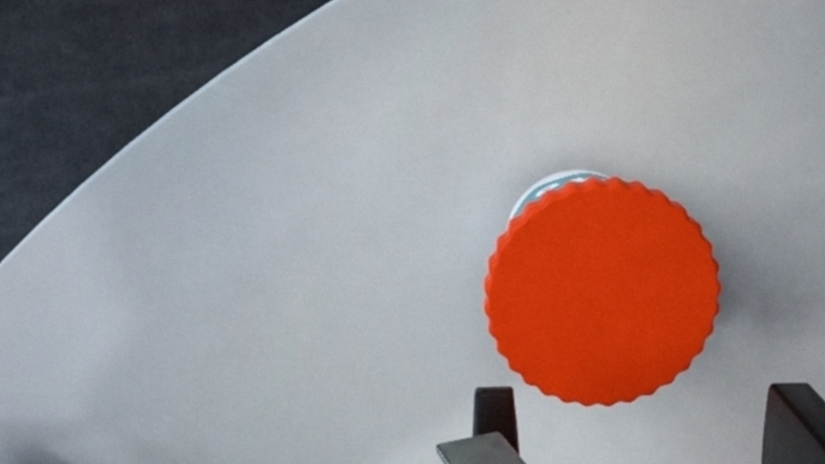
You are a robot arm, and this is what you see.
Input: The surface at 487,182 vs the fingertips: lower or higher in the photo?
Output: Higher.
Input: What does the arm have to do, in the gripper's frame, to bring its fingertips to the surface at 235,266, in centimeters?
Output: left by 9.8, up by 0.7, forward by 8.4
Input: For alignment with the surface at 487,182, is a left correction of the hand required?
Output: Yes.
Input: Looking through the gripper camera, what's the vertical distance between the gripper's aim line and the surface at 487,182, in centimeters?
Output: up by 3.1
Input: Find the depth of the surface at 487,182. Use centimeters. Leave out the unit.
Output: 24.2
